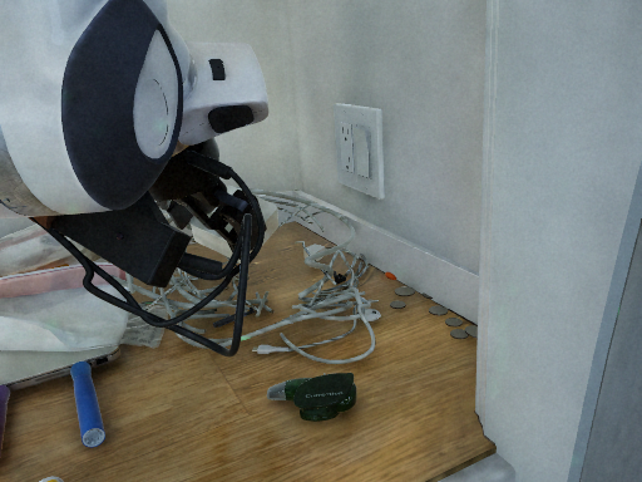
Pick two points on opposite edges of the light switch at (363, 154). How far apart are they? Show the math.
Physical size: about 6.3 cm
Edges: (360, 128), (366, 176)
Apparent size = sqrt((366 - 360)^2 + (176 - 128)^2) = 48 px
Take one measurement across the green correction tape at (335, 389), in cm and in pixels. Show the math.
Physical size: about 3.8 cm
Edges: (309, 377), (317, 421)
Apparent size = sqrt((317 - 309)^2 + (421 - 377)^2) = 45 px
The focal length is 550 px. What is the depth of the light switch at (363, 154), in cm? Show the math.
Depth = focal length * physical size / apparent size = 550 * 6.3 / 48 = 72.2 cm
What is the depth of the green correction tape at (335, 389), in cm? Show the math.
Depth = focal length * physical size / apparent size = 550 * 3.8 / 45 = 46.4 cm
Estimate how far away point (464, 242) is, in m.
0.581
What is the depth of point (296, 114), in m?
0.897
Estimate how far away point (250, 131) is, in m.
0.895
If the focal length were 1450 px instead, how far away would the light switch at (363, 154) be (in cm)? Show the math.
Depth = focal length * physical size / apparent size = 1450 * 6.3 / 48 = 190.3 cm
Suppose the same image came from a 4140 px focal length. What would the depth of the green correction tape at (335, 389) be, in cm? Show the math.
Depth = focal length * physical size / apparent size = 4140 * 3.8 / 45 = 349.6 cm
